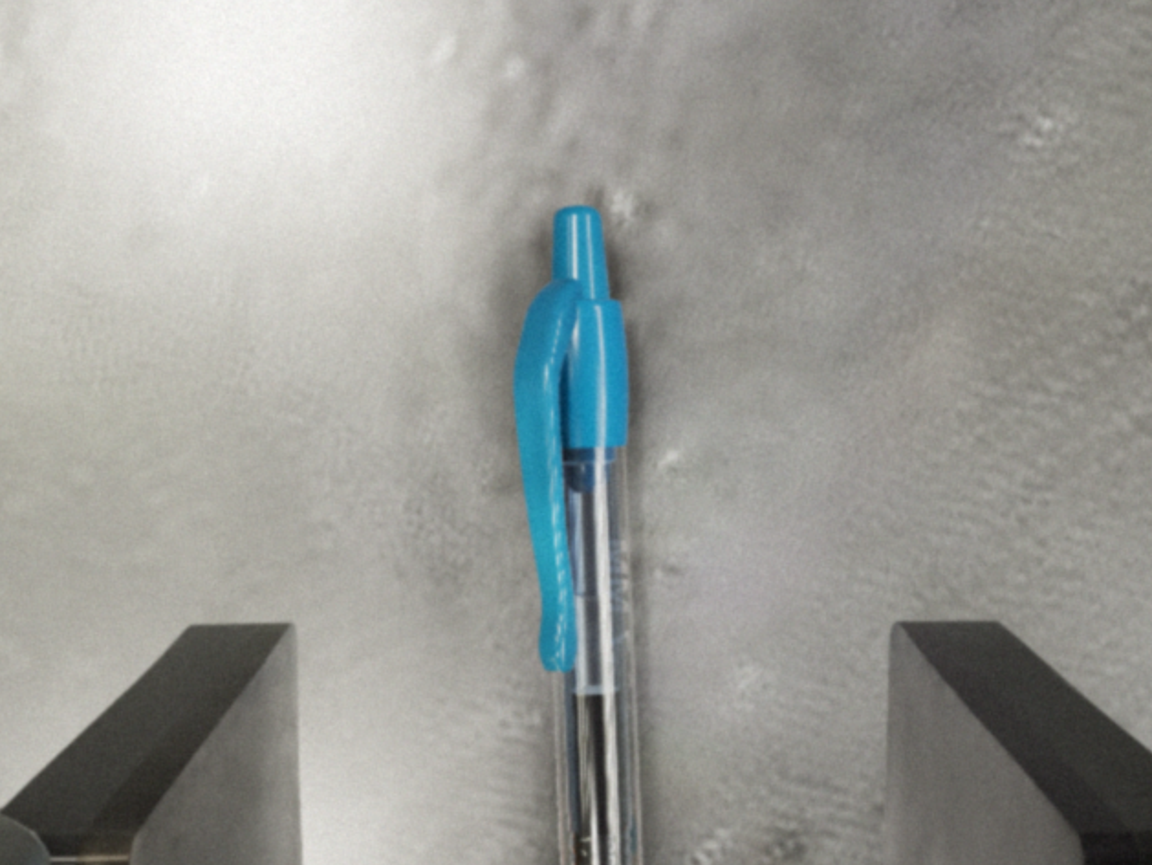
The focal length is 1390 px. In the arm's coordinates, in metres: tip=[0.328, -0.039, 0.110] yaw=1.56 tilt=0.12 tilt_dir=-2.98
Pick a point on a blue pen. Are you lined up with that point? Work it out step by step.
Blue pen: pixel (565, 459)
Spot straight below the gripper: (596, 628)
Offset right in the picture: about -0.004 m
Offset up in the picture: about 0.020 m
Picture right, in the arm's axes = (cos(yaw), sin(yaw)) = (cos(1.56), sin(1.56)) = (0.011, 1.000)
Picture up, in the arm's axes = (-sin(yaw), cos(yaw)) = (-1.000, 0.011)
Move = offset right * picture right + offset up * picture up = -0.004 * (0.011, 1.000) + 0.020 * (-1.000, 0.011) = (-0.020, -0.004) m
Target = tip + move = (0.328, -0.039) + (-0.020, -0.004) = (0.308, -0.043) m
Distance to move = sqrt((-0.020)^2 + (-0.004)^2) = 0.02040 m
Lined up (within 0.02 m)? 0.02040 >= 0.02, so no
